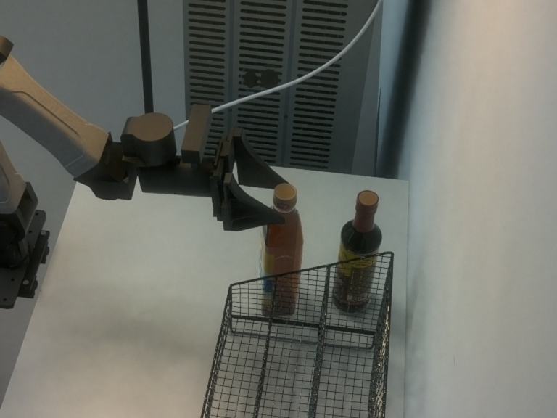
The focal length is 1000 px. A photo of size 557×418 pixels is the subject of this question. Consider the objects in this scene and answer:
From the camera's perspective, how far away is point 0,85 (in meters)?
1.306

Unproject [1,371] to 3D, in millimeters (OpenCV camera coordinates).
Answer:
(-657, 384, 2372)

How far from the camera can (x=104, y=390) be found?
1.496 metres

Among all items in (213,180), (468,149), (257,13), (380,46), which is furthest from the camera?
(380,46)

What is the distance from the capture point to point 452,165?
127.8 centimetres

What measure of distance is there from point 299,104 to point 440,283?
757mm

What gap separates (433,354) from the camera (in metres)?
1.259

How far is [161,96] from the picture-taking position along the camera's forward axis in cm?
303.4

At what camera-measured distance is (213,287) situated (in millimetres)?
1633

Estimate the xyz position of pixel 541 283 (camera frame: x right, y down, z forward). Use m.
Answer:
(0.195, 0.055, 0.743)

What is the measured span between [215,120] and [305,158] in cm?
20.4

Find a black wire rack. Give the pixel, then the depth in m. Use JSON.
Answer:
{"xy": [316, 374], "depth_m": 1.369}

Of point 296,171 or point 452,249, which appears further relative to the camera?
point 296,171

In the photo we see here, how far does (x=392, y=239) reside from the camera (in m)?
1.720

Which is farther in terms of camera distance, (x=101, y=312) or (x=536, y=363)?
(x=101, y=312)

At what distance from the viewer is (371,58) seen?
10.510ft

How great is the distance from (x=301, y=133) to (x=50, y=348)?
702 mm

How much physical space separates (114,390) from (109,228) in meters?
0.318
